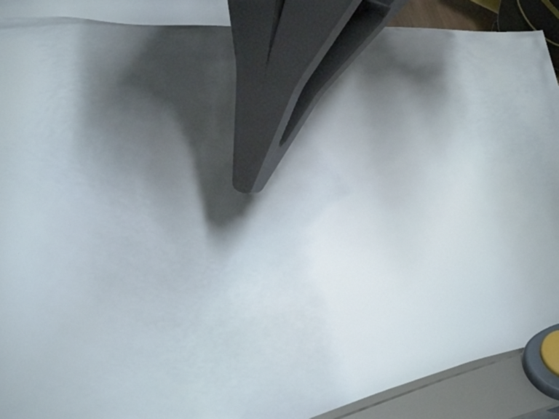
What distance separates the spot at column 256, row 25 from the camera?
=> 26.8 cm
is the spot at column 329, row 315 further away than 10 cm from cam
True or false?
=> True
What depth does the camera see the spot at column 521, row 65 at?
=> 36.3 cm
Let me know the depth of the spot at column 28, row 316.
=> 29.4 cm
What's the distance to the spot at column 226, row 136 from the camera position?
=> 33.4 cm
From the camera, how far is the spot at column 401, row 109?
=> 34.8 cm
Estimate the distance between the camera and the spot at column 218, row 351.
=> 29.4 cm
